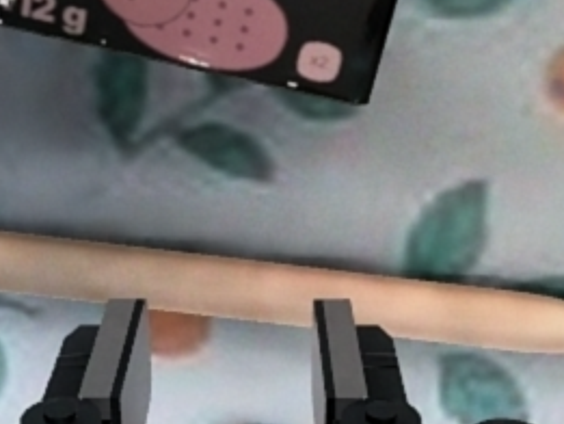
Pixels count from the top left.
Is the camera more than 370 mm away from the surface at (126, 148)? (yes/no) No.
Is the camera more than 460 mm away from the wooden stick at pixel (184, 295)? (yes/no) No.
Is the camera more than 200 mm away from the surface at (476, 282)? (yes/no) Yes.
